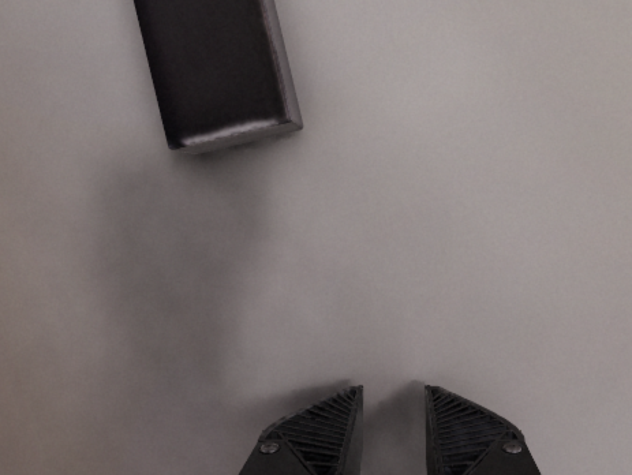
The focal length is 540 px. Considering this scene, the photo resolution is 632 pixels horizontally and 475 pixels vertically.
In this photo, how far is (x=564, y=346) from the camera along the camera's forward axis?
0.19 meters

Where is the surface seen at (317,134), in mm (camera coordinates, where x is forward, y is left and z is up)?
(196, -2, 38)

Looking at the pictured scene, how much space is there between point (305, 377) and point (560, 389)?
9.3 cm

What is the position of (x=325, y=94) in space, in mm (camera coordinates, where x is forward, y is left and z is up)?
(194, -5, 52)

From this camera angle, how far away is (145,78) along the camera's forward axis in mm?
205

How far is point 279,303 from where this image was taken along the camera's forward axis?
0.667 feet

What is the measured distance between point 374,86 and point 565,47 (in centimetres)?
7.1

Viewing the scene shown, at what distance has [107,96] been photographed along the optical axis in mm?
208

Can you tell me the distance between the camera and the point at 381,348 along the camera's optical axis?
198 millimetres

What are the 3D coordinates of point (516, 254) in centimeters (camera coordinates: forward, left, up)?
(18.7, -7.4, -0.6)

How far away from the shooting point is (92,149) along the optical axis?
21.1cm

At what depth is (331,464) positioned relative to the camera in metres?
0.13

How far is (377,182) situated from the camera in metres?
0.19

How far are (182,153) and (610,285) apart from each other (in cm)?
16.3

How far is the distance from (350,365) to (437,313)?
0.04 meters

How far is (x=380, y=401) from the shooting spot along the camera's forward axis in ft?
0.66
